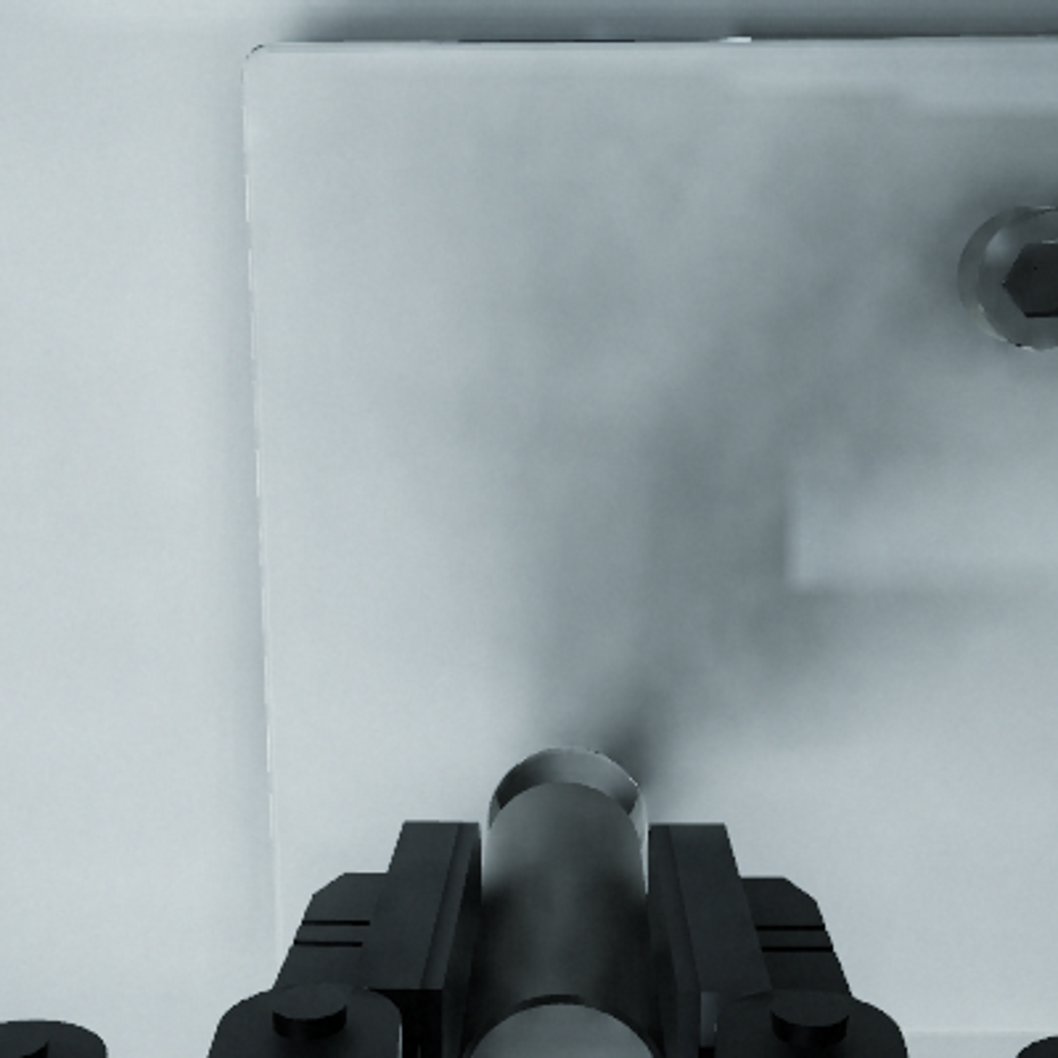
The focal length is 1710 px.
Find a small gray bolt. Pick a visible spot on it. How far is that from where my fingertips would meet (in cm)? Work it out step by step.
Where the fingertips would meet: pixel (563, 956), depth ≈ 15.0 cm
Small gray bolt: pixel (1035, 297), depth ≈ 16.1 cm
Ahead = object depth - fingertip depth = 16.1 - 15.0 = 1.1 cm
Right of the fingertips ≈ 4.5 cm
Down from the fingertips ≈ -5.9 cm
Distance = √(ahead² + right² + down²) = √(1.1² + 4.5² + (-5.9)²) = 7.5 cm
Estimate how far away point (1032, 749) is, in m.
0.18
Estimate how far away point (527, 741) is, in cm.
18.2
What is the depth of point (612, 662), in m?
0.18
